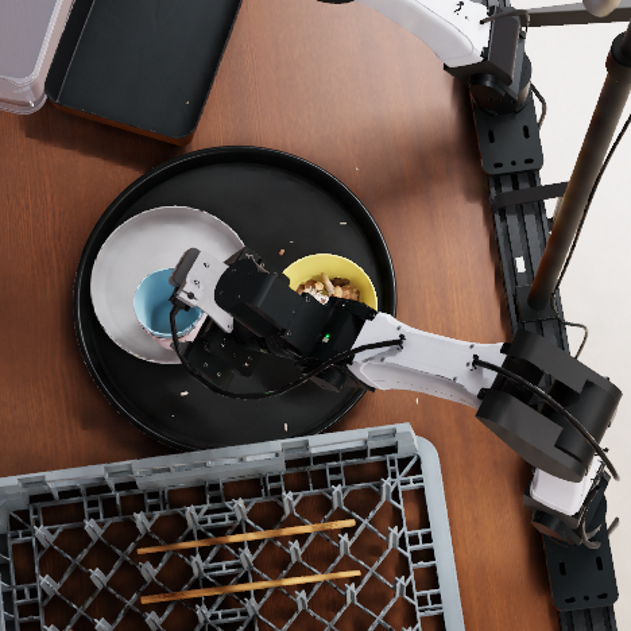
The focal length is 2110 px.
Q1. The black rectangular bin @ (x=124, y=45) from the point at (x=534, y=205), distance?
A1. 0.52 m or so.

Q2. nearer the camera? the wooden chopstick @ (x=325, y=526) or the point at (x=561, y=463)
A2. That's the point at (x=561, y=463).

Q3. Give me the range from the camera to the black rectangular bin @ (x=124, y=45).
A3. Approximately 2.48 m.

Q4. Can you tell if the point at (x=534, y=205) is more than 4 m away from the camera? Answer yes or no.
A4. No.

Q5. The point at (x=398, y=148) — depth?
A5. It's 2.44 m away.

